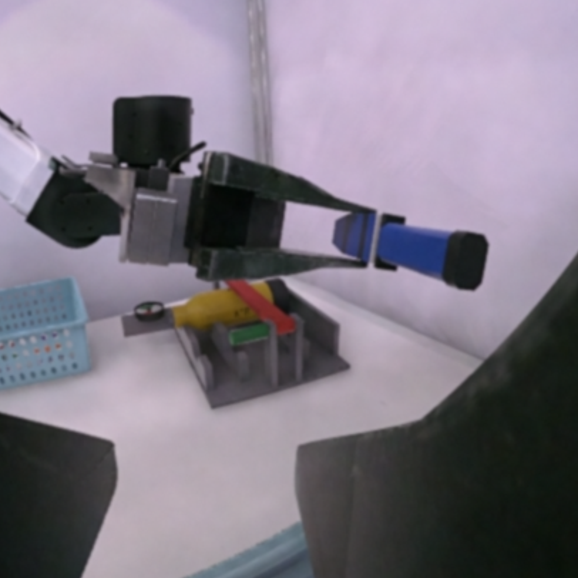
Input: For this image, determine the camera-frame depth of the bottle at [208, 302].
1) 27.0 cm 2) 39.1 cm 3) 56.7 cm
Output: 3) 56.7 cm
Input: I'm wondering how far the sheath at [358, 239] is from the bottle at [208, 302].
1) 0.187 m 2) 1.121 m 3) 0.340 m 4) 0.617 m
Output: 3) 0.340 m
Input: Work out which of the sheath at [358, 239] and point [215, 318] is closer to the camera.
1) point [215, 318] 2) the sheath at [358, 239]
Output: 2) the sheath at [358, 239]
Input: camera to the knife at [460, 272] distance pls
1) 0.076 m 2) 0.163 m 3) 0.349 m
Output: 2) 0.163 m
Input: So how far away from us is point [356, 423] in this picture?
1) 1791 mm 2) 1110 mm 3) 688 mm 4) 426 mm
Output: 4) 426 mm
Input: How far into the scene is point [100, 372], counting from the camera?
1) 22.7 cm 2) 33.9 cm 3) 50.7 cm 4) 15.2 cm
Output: 3) 50.7 cm
